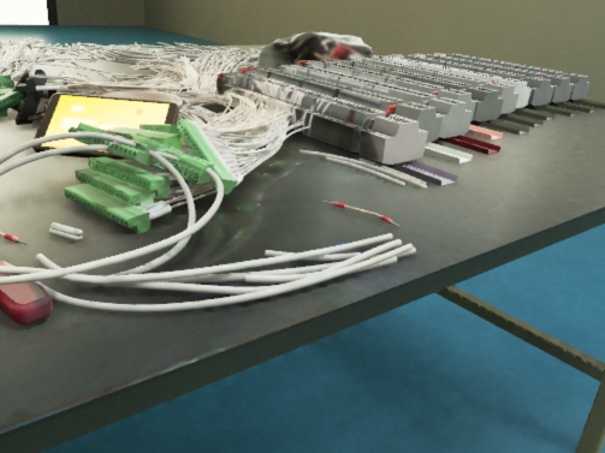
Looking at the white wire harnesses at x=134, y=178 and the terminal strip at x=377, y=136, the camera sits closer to the white wire harnesses.
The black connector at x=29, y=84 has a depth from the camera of 61.1 centimeters.
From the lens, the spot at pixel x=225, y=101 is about 76.1 centimeters away.
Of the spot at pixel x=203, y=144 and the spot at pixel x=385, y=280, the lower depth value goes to the spot at pixel x=385, y=280.
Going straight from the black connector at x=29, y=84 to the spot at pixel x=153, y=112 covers 14.5 centimeters.
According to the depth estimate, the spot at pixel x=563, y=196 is 58.4 centimeters from the camera.
